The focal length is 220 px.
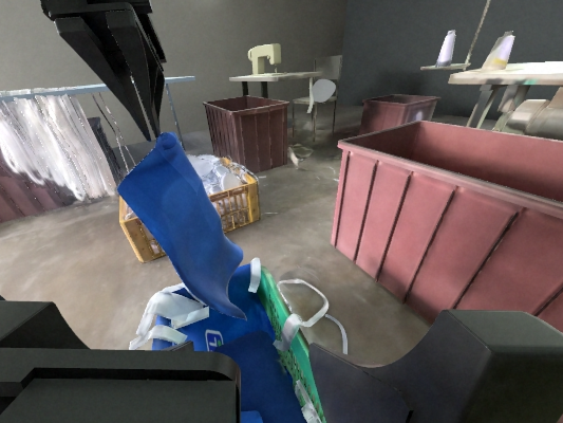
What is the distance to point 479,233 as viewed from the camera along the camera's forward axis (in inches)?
24.92

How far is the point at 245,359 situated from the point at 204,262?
40.7 cm

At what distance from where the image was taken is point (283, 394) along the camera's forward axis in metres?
0.543

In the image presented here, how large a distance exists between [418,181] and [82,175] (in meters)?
1.727

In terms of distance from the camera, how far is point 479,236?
25.01 inches

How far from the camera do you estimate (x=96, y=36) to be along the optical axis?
0.180 meters

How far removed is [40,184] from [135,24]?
1.741m

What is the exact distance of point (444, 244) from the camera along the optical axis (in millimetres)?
715

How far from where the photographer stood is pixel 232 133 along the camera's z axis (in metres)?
1.759

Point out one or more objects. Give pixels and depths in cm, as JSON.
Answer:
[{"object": "maroon bin", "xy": [252, 146], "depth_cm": 186.5}, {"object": "white strap", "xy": [312, 322], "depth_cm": 75.3}, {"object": "yellow plastic crate", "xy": [252, 206], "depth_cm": 131.8}, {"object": "plain blue fabric", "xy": [205, 243], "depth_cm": 35.3}]

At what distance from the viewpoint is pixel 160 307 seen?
0.557 m

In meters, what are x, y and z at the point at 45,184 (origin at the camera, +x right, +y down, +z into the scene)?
(-1.494, -0.166, 1.231)

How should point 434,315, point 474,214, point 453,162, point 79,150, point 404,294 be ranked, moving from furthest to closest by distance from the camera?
point 79,150 → point 453,162 → point 404,294 → point 434,315 → point 474,214

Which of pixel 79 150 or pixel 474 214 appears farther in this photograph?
pixel 79 150

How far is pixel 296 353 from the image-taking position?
0.596 metres

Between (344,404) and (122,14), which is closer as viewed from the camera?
(344,404)

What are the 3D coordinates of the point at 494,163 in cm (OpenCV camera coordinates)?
(80.6, -18.4, 95.7)

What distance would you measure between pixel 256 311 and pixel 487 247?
67.6cm
